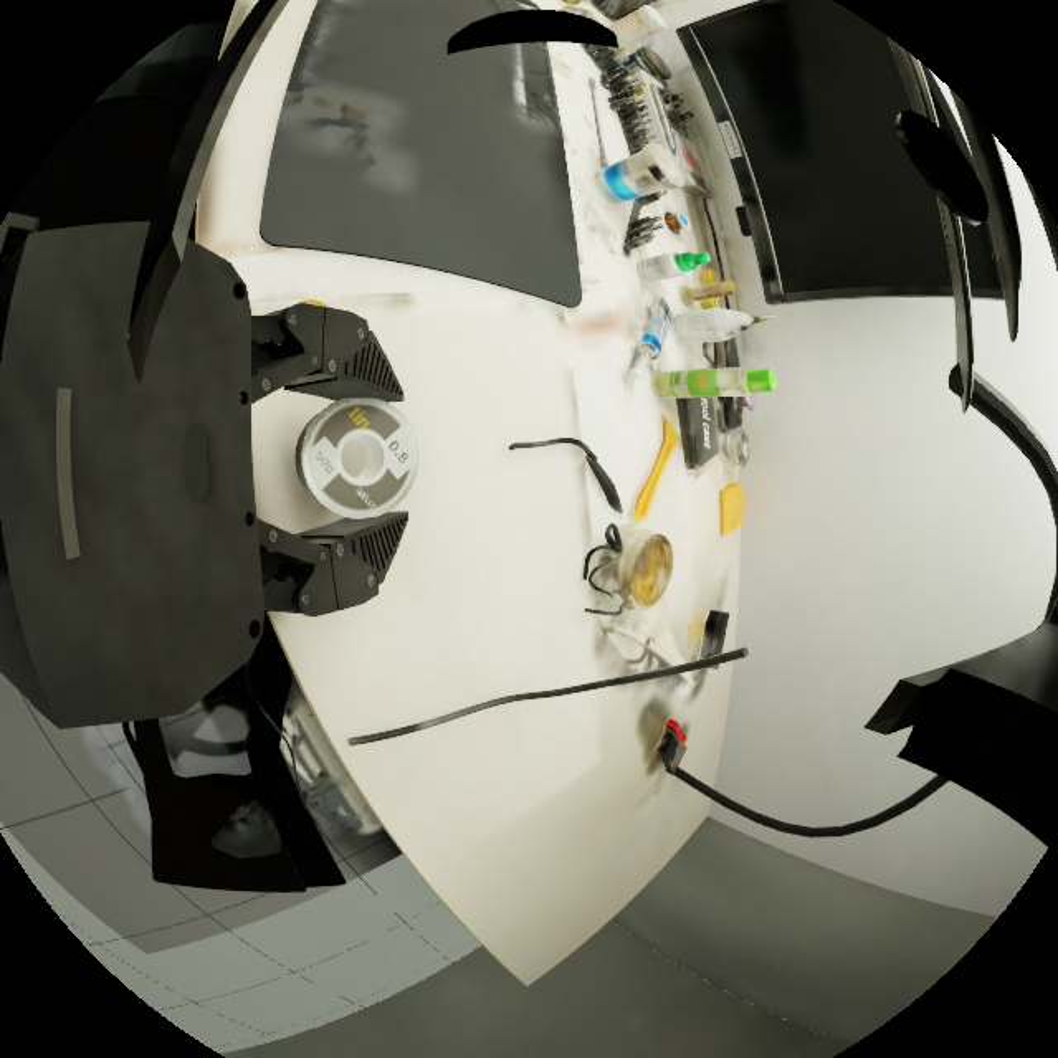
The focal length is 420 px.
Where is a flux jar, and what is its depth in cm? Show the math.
Position in the image: (643, 552)
Edge pixels: (628, 609), (642, 529)
Size in the image = √((642 - 628)² + (609 - 529)²) = 81 px
True size ≈ 7.7 cm
Distance = focal length · true size / size in the image = 420 · 7.7 / 81 = 39.9 cm
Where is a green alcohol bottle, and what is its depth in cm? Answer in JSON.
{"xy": [700, 382], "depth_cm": 37.0}
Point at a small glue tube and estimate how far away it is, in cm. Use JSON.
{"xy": [657, 331], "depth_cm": 38.2}
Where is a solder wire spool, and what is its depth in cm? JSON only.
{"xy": [387, 465], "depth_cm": 18.7}
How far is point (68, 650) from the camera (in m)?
0.028
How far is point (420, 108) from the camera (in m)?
0.200
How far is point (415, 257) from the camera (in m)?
0.231
